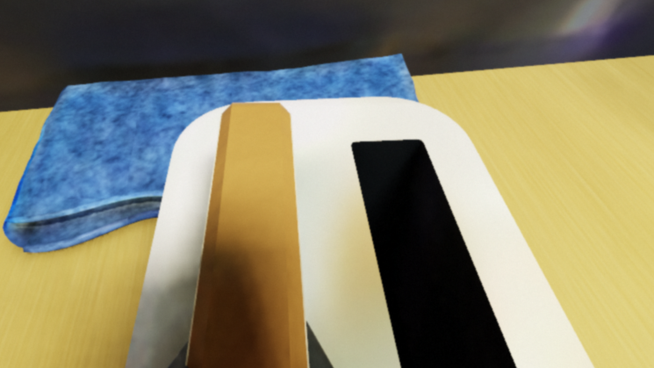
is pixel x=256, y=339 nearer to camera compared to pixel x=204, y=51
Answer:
Yes
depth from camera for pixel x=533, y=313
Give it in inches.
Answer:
4.9
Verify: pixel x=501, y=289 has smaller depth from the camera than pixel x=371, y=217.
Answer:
Yes
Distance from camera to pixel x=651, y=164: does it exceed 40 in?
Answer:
No
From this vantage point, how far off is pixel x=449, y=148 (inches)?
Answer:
6.5
